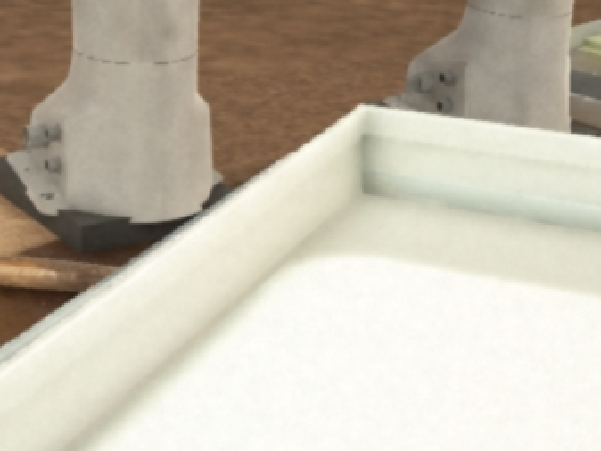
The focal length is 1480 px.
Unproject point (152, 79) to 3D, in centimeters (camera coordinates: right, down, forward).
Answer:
(-12.8, -12.6, 128.0)

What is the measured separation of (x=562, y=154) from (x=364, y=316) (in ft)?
0.334

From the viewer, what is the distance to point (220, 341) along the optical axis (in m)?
0.374

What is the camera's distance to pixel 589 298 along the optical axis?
1.342ft

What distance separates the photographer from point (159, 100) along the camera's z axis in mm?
1289

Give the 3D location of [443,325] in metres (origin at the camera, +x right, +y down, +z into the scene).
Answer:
(0.037, 0.026, 0.389)

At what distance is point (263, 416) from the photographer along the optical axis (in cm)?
33.7

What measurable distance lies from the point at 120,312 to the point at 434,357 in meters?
0.083

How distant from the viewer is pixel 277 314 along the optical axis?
1.284 feet

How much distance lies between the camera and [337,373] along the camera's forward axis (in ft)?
1.179

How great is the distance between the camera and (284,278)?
0.415 m

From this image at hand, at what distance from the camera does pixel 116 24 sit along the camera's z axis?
1260 mm

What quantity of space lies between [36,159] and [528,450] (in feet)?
3.712

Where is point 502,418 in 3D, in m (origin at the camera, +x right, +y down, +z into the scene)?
(0.046, 0.044, 0.341)

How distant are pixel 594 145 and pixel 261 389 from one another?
156 mm

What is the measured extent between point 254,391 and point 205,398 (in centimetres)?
1.2

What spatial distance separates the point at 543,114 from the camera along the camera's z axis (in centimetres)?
155.9
